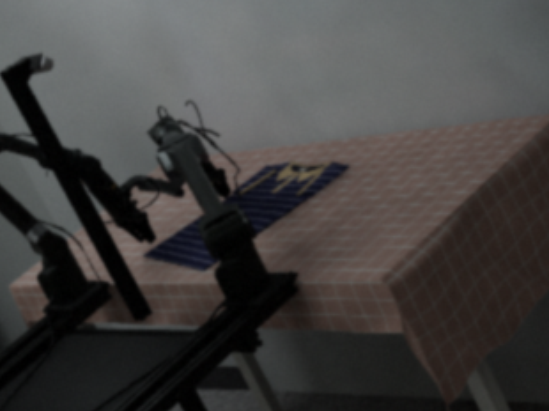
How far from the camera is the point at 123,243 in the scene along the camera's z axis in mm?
3890

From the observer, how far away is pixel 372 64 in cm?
366.2

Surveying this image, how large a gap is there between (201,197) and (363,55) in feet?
2.015

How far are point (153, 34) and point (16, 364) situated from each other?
99.2 cm

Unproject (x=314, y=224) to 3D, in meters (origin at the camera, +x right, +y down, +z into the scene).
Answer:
(0.083, 0.039, 3.453)

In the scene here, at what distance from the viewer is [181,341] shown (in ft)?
10.692

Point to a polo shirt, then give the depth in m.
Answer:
[266,185], 3.788 m

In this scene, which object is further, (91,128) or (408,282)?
(91,128)

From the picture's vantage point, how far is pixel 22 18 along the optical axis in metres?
4.394

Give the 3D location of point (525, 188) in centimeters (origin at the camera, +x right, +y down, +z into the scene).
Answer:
(49.5, -3.3, 330.7)

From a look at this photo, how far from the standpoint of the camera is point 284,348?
4.475 m

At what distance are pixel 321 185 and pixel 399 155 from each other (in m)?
0.180

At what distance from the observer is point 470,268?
318.5 cm

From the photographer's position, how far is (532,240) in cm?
331.1

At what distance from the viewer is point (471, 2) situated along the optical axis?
3386 mm

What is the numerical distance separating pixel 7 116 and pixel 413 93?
4.930ft
